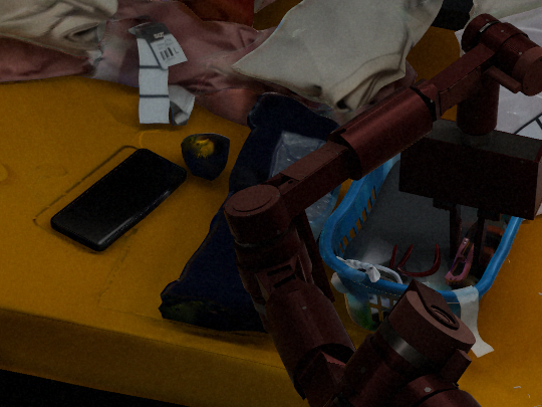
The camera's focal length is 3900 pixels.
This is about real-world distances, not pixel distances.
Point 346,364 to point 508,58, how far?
0.56 metres.
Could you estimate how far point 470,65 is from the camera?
4.28 metres.
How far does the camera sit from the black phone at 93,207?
4.66 metres.
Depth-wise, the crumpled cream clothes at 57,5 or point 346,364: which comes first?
Point 346,364.
